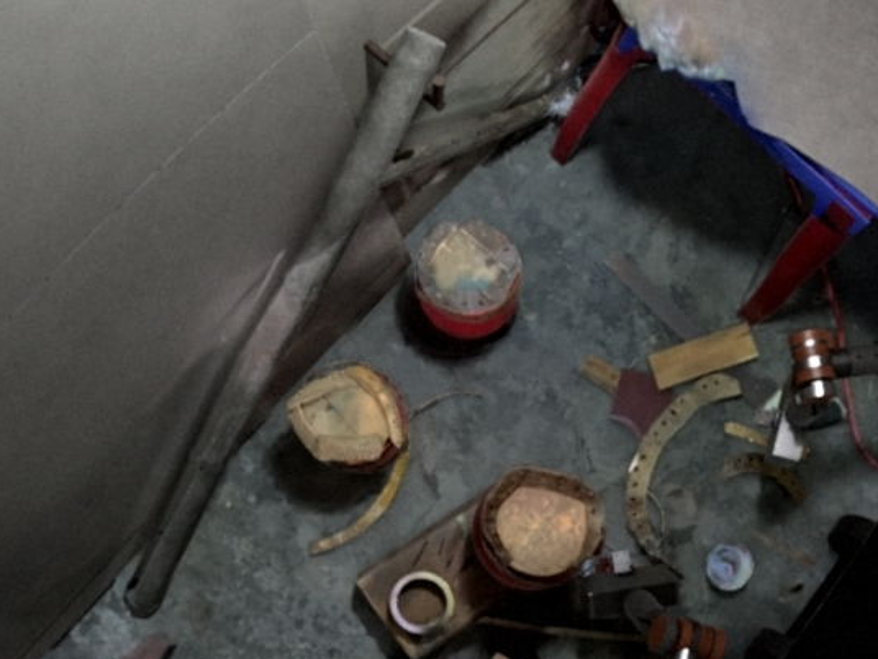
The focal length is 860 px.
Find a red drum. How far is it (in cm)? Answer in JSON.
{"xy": [470, 269], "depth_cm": 137.4}
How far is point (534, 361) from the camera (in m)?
1.558
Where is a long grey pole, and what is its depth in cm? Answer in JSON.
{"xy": [259, 351], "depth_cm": 114.9}
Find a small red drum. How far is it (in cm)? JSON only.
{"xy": [564, 512], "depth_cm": 115.5}
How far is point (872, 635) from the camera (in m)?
1.088
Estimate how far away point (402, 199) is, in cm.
149.9
